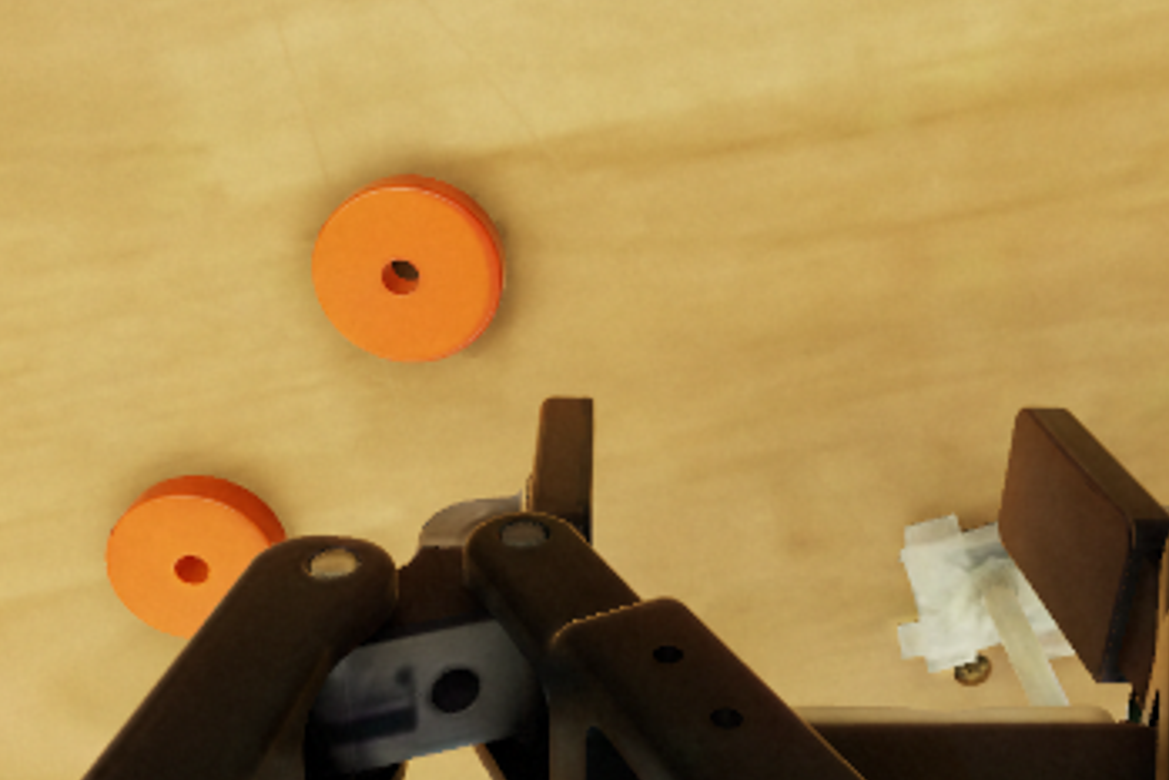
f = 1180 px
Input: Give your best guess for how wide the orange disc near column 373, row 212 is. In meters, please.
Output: 0.037 m
